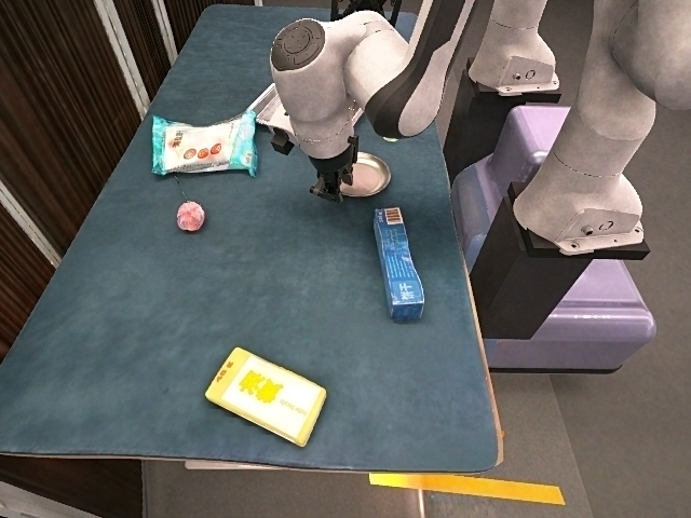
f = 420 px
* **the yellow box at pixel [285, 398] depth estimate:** 558 millimeters.
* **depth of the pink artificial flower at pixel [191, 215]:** 731 millimeters.
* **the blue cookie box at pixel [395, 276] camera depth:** 652 millimeters.
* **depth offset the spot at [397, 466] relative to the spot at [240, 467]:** -637 millimeters.
